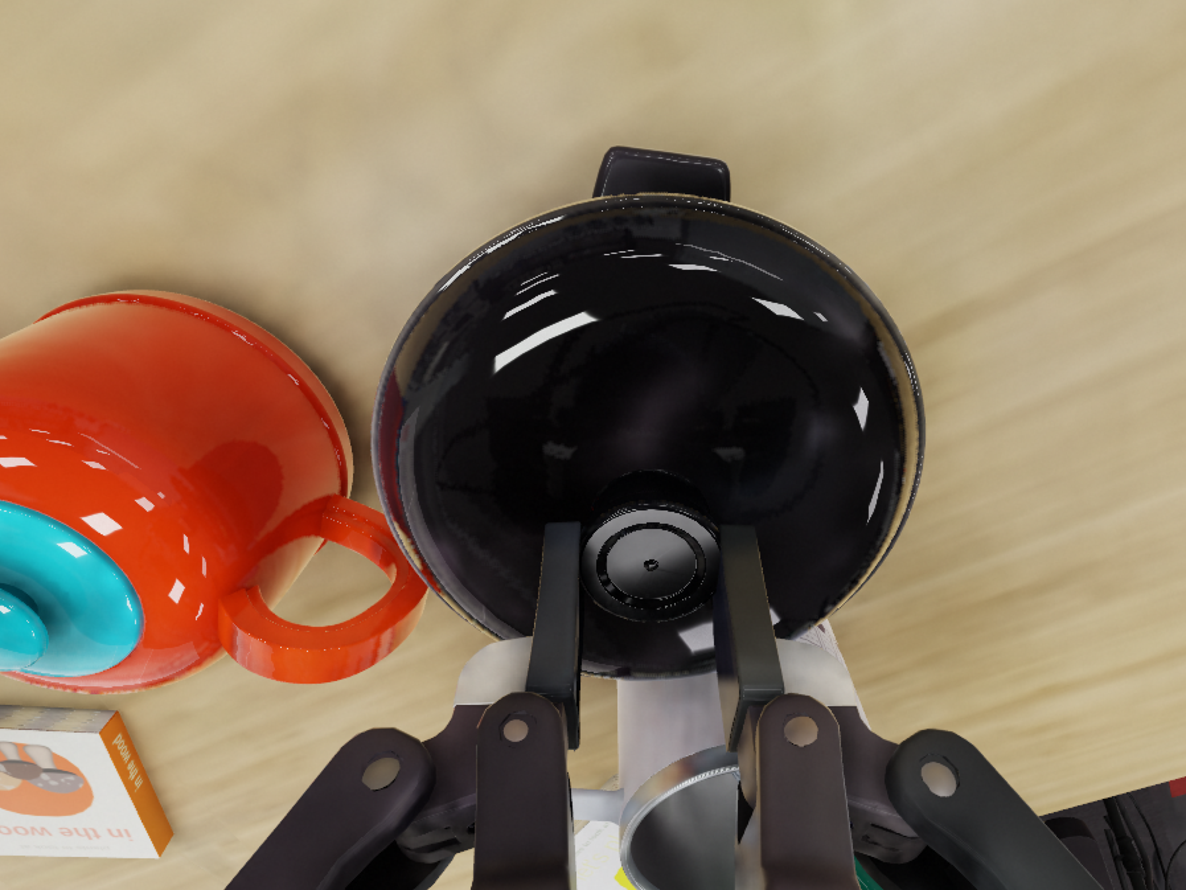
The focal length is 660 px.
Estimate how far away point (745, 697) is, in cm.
10.3
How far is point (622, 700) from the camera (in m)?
0.241
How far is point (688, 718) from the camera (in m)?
0.202
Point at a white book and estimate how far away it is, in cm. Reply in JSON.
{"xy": [56, 787], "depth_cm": 31.5}
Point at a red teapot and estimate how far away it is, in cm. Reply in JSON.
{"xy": [212, 511], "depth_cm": 16.7}
